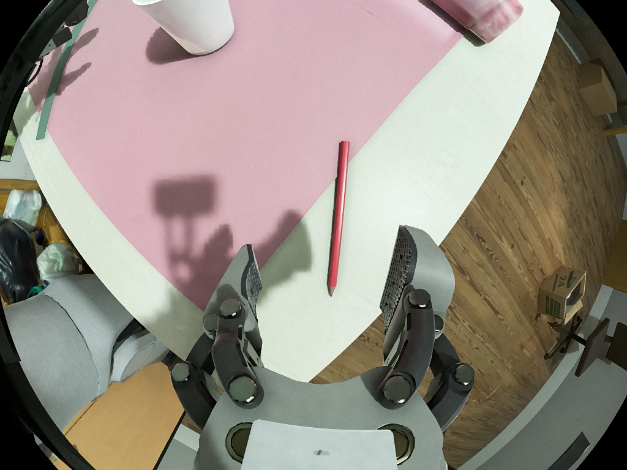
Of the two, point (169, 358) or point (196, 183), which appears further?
point (169, 358)

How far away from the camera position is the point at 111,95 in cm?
20.5

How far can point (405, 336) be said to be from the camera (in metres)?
0.068

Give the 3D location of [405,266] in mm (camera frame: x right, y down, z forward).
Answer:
(37, 13, 92)

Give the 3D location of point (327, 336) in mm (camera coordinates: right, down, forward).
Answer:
(15, 115, 256)

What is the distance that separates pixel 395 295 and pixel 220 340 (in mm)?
77

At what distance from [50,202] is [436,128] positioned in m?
0.564

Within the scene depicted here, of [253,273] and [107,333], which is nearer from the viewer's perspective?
[253,273]

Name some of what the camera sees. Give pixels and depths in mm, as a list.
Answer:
- red pencil (342, 181): 224 mm

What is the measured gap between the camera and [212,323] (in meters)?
0.084

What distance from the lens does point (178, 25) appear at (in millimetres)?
137

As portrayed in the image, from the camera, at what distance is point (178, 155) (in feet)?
0.727

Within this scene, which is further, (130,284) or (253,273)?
(130,284)

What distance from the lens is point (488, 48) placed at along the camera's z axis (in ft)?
0.689

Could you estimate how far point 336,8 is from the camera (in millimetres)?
201

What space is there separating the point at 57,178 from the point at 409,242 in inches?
18.15

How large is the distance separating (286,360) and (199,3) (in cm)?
37.7

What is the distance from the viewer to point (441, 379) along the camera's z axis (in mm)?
68
